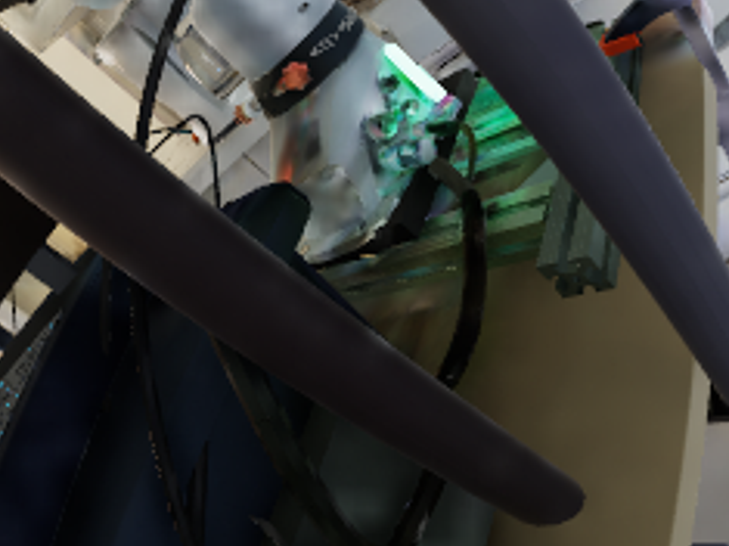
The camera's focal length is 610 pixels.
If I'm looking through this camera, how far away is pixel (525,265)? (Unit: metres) About 0.42m.
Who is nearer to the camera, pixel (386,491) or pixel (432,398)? Pixel (432,398).
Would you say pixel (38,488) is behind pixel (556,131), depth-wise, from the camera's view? Yes.
